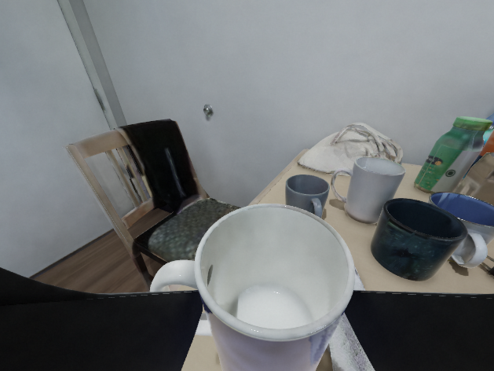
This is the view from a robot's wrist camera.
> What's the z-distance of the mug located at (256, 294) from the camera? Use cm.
16.6
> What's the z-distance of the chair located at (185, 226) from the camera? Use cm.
85.3
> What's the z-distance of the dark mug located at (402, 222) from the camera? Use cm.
35.3
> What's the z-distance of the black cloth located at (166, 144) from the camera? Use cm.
89.8
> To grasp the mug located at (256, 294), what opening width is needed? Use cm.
8.0
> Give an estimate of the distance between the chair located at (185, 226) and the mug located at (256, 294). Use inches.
30.1
